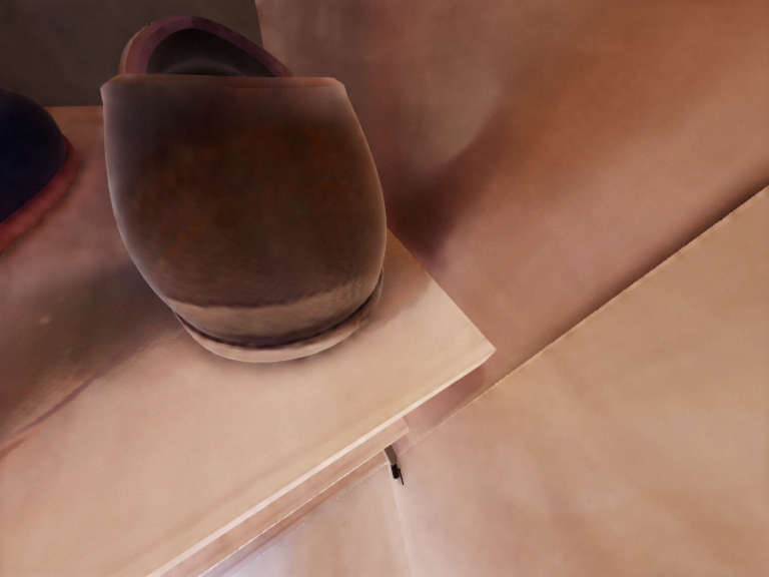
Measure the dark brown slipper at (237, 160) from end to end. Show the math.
Real size ≈ 13.1 cm
Opposite edges: (202, 18), (287, 359)
Size in pixels = √((287 - 202)² + (359 - 18)²) = 351 px
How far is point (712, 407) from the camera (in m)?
0.046
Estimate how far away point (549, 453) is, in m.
0.084
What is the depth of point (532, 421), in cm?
9.0
